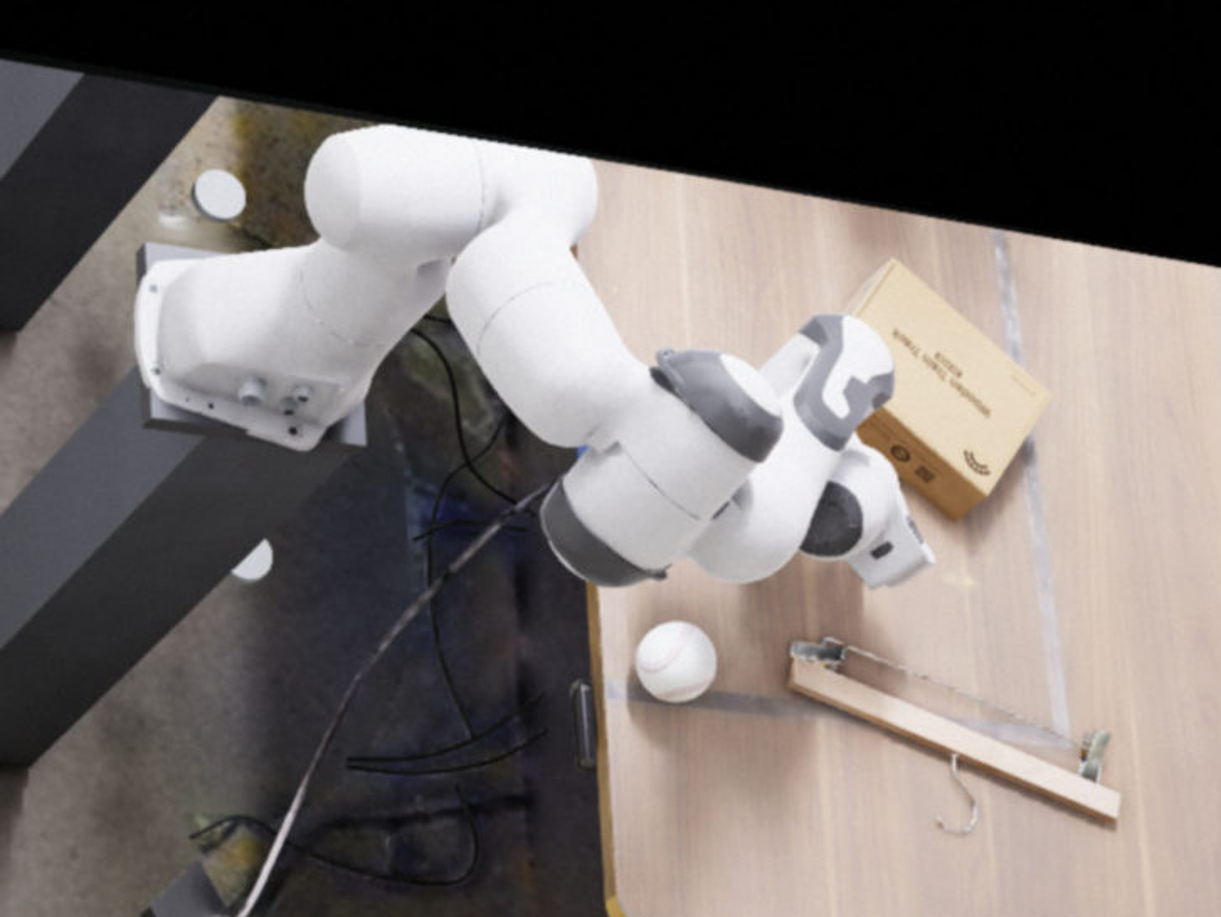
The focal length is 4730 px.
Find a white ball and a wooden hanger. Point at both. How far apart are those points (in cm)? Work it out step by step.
White ball: pixel (675, 660), depth ≈ 421.2 cm
Wooden hanger: pixel (816, 675), depth ≈ 434.4 cm
Offset across the image ≈ 12.6 cm
Depth offset = 434.4 - 421.2 = 13.2 cm
Distance = √(offset across the image² + depth offset²) = √(12.6² + 13.2²) = 18.2 cm
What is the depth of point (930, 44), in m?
2.592
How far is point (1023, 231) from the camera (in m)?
2.631
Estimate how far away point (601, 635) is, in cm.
426.6
